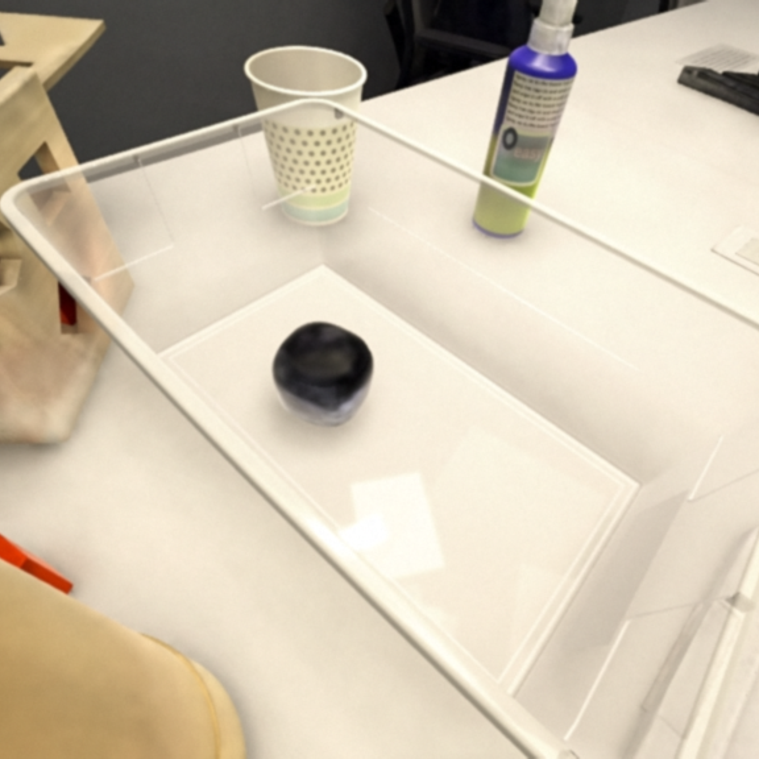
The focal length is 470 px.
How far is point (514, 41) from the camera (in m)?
1.249
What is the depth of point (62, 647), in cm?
8.1
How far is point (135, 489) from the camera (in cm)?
25.2
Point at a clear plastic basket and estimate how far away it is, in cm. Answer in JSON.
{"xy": [637, 406], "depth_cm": 26.1}
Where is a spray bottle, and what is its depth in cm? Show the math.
Position in the image: (535, 107)
Edge pixels: (496, 108), (558, 128)
Size in the image = √((558 − 496)² + (128 − 108)²) = 65 px
Physical size ≈ 5.1 cm
Depth = focal length × physical size / size in the image = 470 × 5.1 / 65 = 36.9 cm
